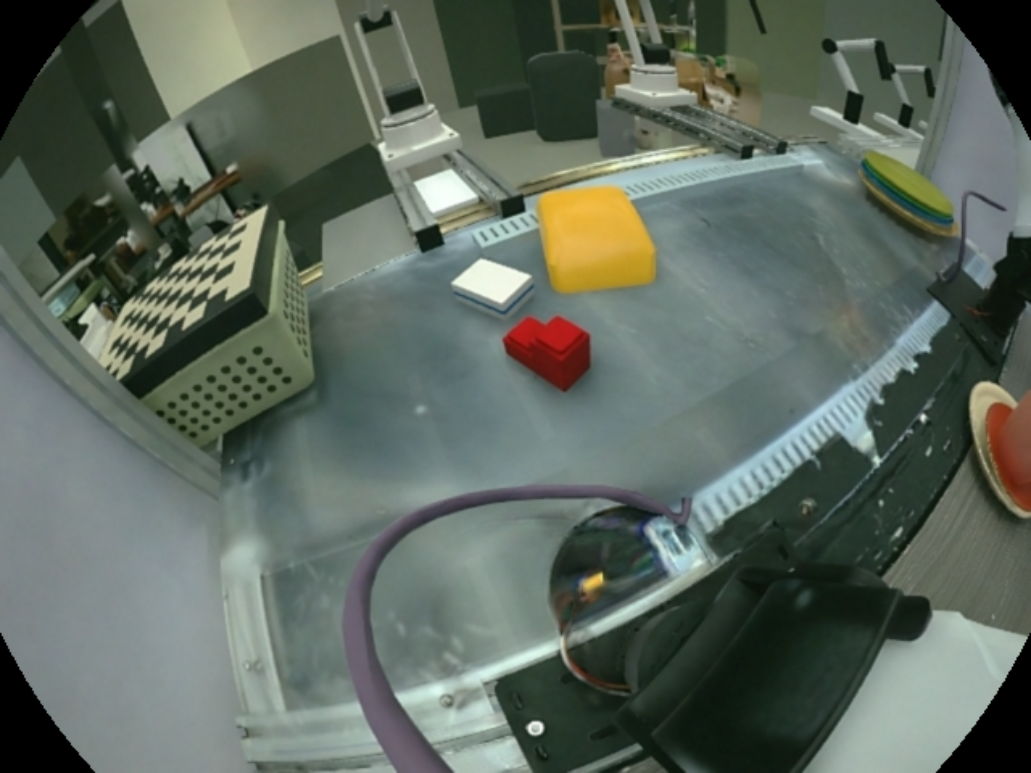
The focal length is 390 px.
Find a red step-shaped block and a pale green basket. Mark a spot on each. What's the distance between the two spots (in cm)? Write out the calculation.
Red step-shaped block: pixel (561, 356), depth ≈ 26.5 cm
Pale green basket: pixel (258, 372), depth ≈ 29.3 cm
Offset in the image plane ≈ 25.6 cm
Depth offset = 29.3 - 26.5 = 2.8 cm
Straight-line distance = √(offset in the image plane² + depth offset²) = √(25.6² + 2.8²) = 25.8 cm
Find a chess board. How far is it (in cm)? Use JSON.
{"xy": [137, 342], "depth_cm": 24.3}
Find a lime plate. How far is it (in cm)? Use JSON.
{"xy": [883, 168], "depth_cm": 41.3}
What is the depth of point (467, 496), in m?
0.164
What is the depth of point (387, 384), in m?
0.327
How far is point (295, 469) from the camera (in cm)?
28.9
